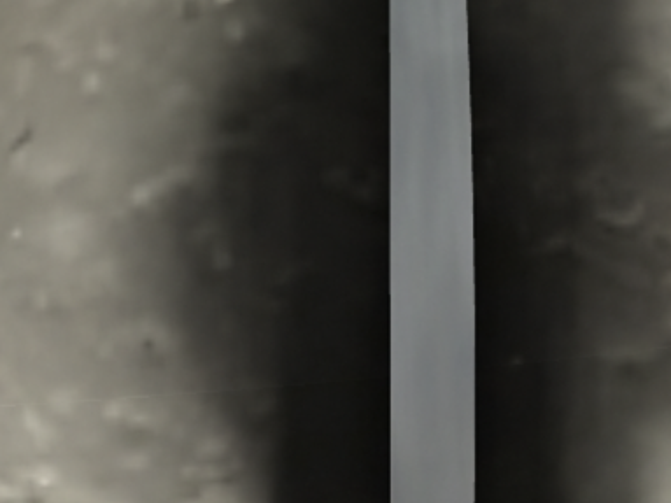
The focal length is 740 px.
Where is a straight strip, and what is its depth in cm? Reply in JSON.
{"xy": [438, 311], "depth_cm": 12.4}
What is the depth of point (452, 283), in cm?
12.4
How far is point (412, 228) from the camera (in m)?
0.125
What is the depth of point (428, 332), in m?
0.124
